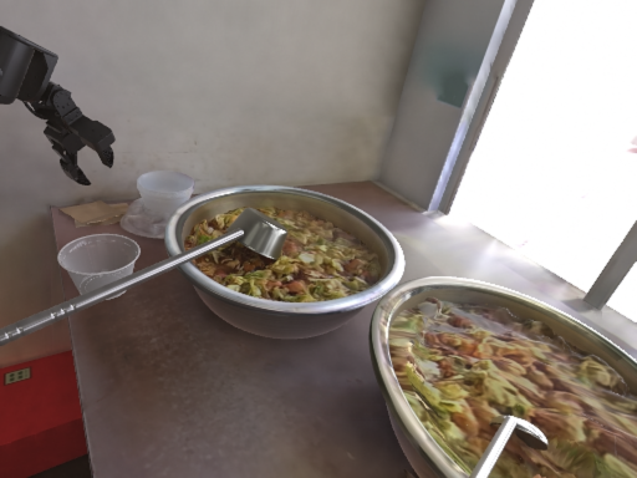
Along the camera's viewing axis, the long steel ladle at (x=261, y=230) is 79.6 centimeters out.
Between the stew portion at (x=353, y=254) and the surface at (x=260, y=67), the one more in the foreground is the stew portion at (x=353, y=254).
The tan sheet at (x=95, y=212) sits 104.6 centimeters from the camera.
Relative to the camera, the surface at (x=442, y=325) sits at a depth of 74.6 centimeters.
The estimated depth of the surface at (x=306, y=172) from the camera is 146.0 centimeters.
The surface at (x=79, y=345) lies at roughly 68.8 centimeters from the camera.
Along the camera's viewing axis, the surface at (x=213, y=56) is 108.1 centimeters out.
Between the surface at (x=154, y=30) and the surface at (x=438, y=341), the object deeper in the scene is the surface at (x=154, y=30).
